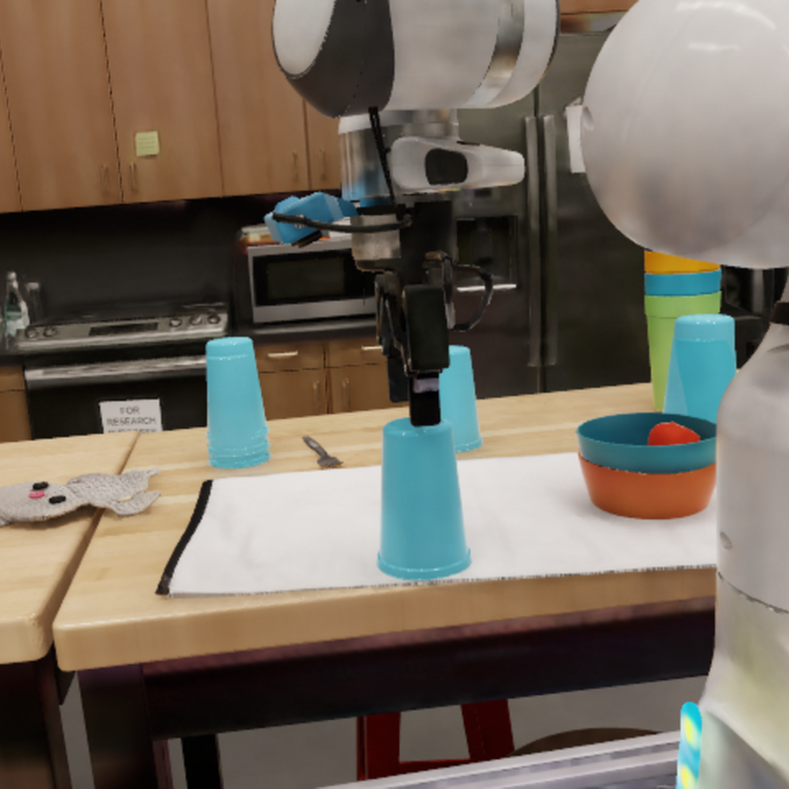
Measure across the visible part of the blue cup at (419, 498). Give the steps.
True size ≈ 6.1 cm
Edges: (381, 498), (461, 498)
Size in pixels = 461 - 381 = 80 px
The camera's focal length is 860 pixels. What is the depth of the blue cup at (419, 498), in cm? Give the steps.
Depth = focal length × true size / size in pixels = 860 × 6.1 / 80 = 65.6 cm
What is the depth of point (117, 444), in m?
1.171
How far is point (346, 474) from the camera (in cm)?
93.2
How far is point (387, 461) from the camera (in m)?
0.661
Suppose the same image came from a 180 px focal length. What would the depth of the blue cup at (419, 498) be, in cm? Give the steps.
Depth = focal length × true size / size in pixels = 180 × 6.1 / 80 = 13.7 cm
